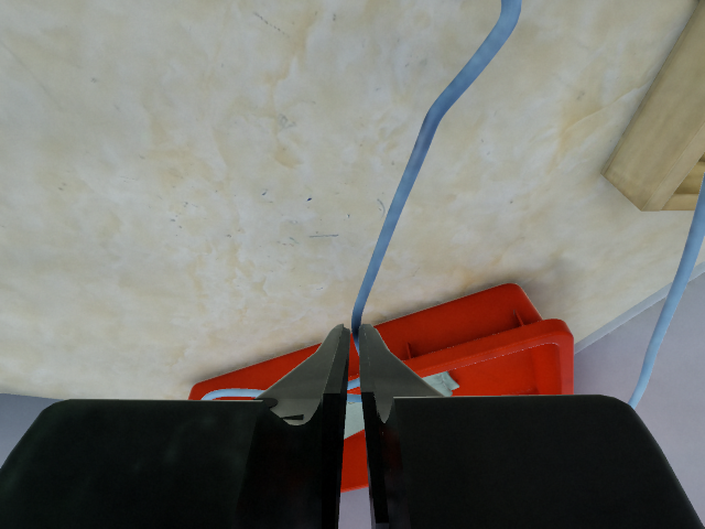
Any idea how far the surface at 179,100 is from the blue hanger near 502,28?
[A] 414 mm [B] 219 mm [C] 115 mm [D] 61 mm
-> B
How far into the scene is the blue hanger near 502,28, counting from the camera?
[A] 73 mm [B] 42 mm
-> A
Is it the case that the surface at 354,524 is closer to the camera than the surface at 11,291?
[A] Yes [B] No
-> B
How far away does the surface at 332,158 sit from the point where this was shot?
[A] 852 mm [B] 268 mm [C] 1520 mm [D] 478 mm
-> B
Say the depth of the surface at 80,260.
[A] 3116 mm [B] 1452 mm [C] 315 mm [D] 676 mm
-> C
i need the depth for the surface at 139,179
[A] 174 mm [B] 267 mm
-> B
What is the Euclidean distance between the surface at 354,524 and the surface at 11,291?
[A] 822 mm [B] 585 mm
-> B
